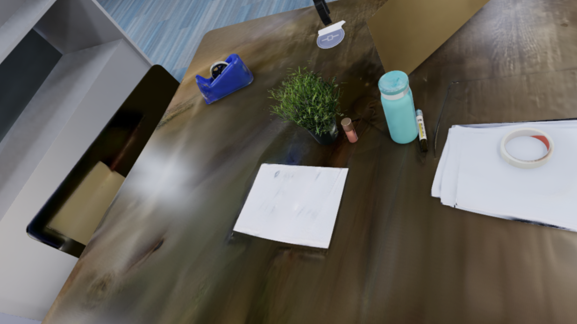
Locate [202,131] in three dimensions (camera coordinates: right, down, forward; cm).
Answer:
(-31.6, -11.2, 126.3)

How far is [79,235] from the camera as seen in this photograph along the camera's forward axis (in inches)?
56.59

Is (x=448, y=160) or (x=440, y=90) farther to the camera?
(x=440, y=90)

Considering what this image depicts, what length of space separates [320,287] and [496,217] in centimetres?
40.1

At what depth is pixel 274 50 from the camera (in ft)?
4.466

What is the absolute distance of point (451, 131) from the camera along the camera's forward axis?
85.5cm

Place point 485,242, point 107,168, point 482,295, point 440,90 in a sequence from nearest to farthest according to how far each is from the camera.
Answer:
point 482,295, point 485,242, point 440,90, point 107,168

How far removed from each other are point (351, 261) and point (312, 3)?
8.352 ft

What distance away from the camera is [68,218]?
1402 millimetres

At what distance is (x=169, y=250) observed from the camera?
101.4 centimetres

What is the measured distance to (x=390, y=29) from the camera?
85.0 centimetres

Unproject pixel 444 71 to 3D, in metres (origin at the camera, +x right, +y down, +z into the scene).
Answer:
(0.438, -0.254, 0.972)

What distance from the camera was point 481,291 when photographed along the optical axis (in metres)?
0.654

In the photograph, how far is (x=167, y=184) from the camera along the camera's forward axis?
1180mm

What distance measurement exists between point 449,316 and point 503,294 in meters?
0.105

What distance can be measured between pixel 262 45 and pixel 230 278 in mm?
939

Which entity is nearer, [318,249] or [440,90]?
[318,249]

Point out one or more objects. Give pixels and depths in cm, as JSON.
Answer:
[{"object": "green potted plant", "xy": [322, 123], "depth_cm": 92.0}, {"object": "round sticker", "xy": [330, 36], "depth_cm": 126.3}, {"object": "teal water bottle", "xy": [401, 102], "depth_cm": 77.5}, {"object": "blue tape dispenser", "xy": [239, 79], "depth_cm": 128.0}, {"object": "marker", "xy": [422, 130], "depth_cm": 87.8}, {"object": "white paper sheet", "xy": [284, 213], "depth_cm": 92.3}]
